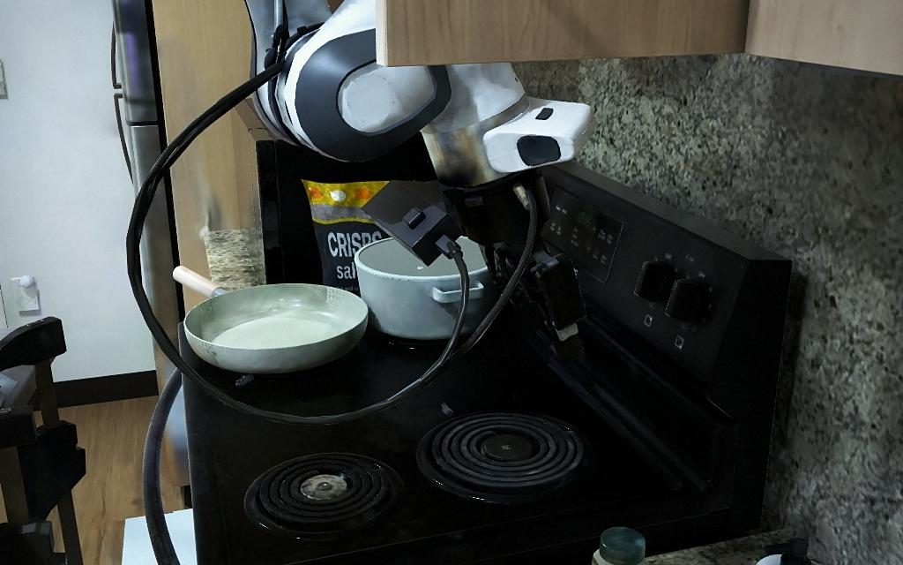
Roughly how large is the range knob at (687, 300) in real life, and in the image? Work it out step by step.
Real size ≈ 5.1 cm
Opposite edges: (681, 322), (694, 279)
Size in the image = sqrt((694 - 681)^2 + (322 - 279)^2) = 45 px
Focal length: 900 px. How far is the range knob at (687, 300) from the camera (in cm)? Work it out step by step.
Depth = focal length * real size / size in the image = 900 * 5.1 / 45 = 102.0 cm
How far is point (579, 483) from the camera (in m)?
1.07
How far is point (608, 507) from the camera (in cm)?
101.4
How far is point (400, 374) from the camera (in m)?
1.37
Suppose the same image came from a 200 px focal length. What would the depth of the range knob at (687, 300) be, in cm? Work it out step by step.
Depth = focal length * real size / size in the image = 200 * 5.1 / 45 = 22.7 cm
